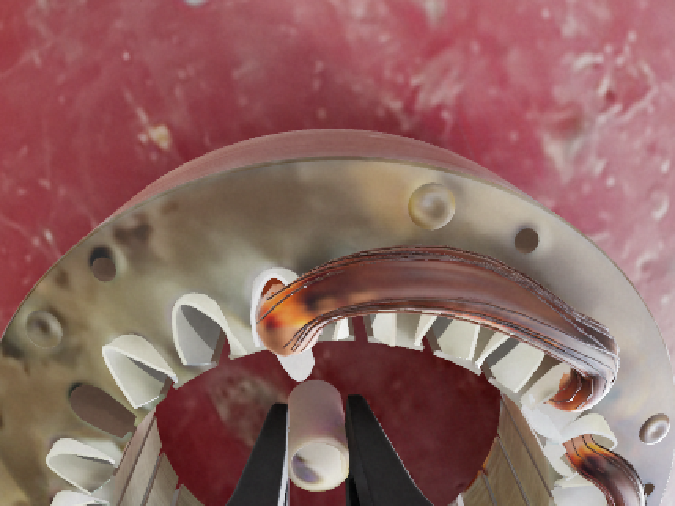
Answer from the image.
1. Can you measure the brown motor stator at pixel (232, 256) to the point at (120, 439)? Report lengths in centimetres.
Around 4.1 cm
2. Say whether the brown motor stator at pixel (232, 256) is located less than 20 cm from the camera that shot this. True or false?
True
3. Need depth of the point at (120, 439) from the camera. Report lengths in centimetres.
Around 9.8 cm
